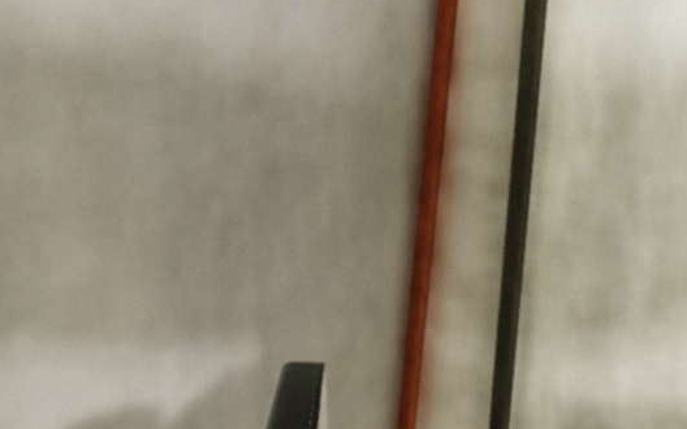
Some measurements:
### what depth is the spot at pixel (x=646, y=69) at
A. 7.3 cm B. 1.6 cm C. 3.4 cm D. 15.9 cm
D

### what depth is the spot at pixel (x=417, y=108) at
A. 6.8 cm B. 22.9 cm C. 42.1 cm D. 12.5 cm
B

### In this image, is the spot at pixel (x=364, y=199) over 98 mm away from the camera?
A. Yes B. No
A

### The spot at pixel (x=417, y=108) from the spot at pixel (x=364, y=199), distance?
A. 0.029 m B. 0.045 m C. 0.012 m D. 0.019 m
A

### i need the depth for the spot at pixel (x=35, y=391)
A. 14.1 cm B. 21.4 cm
A

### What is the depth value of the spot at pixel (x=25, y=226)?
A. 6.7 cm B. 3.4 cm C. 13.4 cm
C

